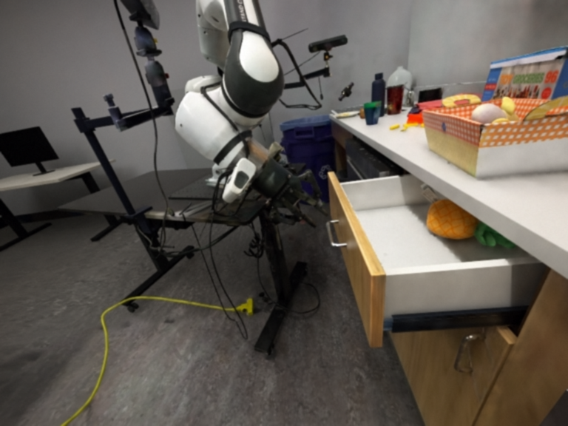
Pixel (x=288, y=153) lies at a distance from the dark red container at pixel (x=394, y=102) of about 110.2 cm.
Pixel (x=206, y=276) lies at a distance from pixel (x=355, y=271) of about 146.9 cm.
Pixel (x=484, y=122) lies at a distance from pixel (x=350, y=313) of about 104.2 cm.
Pixel (x=243, y=197) lies at a distance from pixel (x=152, y=56) of about 30.1 cm.
Pixel (x=355, y=271) has a depth from the camera of 40.6 cm.
Seen from the camera, the dark red container at pixel (x=394, y=102) lies at a depth of 124.5 cm.
